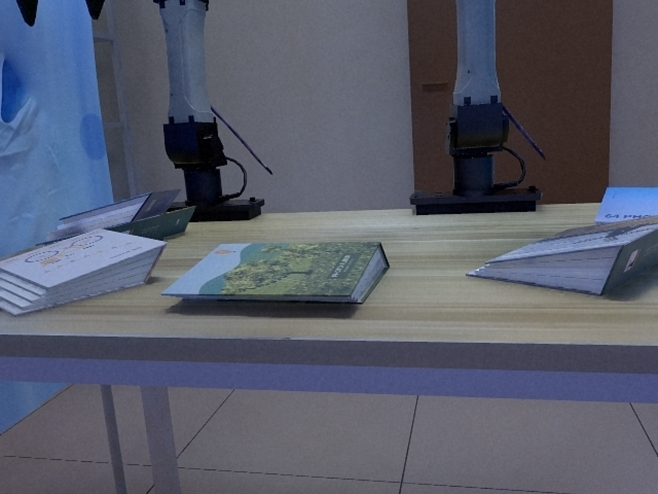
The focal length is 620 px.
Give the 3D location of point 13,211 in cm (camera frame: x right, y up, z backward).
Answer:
(-47.7, 5.4, -94.2)

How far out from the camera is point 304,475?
160.9 cm

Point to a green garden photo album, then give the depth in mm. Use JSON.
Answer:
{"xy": [259, 267], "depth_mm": 591}

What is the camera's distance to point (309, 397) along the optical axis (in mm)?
2055

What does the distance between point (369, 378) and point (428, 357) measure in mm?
72

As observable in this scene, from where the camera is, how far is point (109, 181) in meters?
1.185

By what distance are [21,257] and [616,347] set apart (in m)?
0.632

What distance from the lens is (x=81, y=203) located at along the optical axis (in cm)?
110.0

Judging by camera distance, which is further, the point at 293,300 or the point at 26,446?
the point at 26,446

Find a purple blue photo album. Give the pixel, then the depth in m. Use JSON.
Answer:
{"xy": [92, 219], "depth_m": 0.827}

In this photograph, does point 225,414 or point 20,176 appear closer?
point 20,176

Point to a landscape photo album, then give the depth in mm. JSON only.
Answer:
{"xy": [624, 248], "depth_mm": 498}

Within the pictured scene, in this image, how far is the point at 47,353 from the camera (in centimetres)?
52.3

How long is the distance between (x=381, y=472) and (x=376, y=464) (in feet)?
0.135

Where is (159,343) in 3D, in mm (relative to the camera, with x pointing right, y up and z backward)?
(-135, -77, -495)

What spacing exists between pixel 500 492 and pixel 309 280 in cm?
117.0

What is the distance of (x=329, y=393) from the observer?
6.811 feet

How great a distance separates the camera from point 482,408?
6.245 feet

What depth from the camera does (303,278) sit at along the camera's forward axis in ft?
1.807
